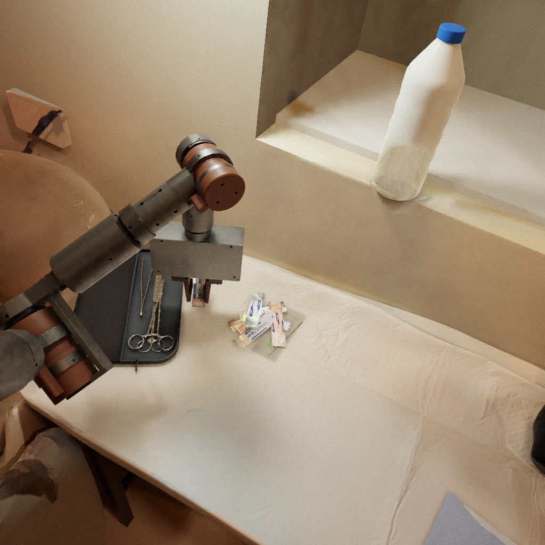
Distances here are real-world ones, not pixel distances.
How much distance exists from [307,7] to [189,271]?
47.4 cm

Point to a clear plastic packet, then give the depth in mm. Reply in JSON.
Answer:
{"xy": [270, 352], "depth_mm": 811}

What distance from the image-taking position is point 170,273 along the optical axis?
2.465ft

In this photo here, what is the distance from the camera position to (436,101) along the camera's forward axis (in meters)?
0.59

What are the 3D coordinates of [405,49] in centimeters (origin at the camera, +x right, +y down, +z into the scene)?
(30.0, -50.2, 103.3)

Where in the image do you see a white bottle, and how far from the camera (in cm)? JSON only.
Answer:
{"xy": [430, 107], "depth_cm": 60.1}

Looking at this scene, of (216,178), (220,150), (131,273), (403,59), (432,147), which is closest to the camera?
(216,178)

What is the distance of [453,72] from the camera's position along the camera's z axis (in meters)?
0.58

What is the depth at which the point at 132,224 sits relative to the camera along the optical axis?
567mm

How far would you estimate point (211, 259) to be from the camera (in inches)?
28.66

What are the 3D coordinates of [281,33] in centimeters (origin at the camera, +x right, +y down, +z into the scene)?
(1.4, -37.1, 71.1)

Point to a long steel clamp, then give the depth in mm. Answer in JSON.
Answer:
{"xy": [161, 286], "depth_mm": 876}

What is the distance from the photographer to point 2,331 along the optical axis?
0.50m

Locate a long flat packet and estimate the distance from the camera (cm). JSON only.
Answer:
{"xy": [251, 315], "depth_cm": 85.4}

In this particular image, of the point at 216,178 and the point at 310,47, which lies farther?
the point at 310,47

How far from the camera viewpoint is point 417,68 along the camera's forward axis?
588mm

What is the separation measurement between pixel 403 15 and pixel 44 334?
95.1 cm

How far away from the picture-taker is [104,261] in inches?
22.46

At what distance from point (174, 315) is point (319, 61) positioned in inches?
22.42

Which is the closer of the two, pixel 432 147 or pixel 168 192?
pixel 168 192

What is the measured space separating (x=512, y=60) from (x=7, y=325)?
1.04m
